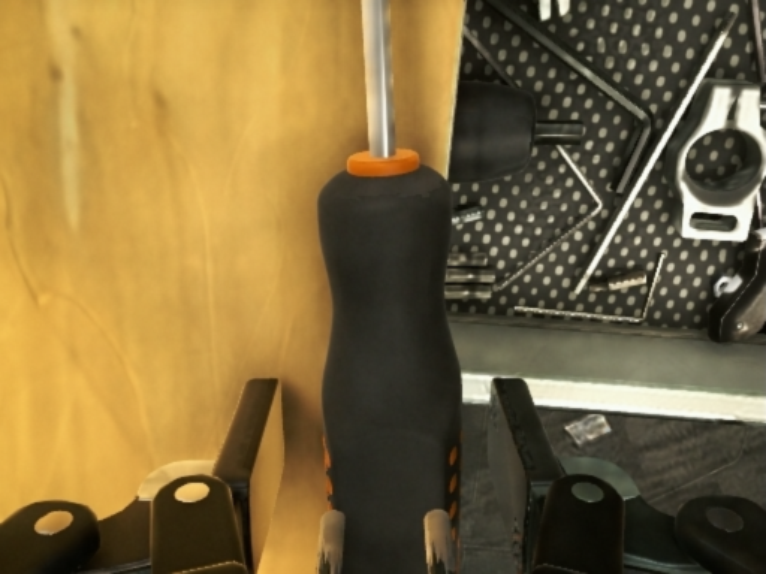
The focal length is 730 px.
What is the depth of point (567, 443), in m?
1.176
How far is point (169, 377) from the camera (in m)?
0.156
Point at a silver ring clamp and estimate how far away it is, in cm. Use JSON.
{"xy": [730, 198], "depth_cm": 24.4}
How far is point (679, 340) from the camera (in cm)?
27.3
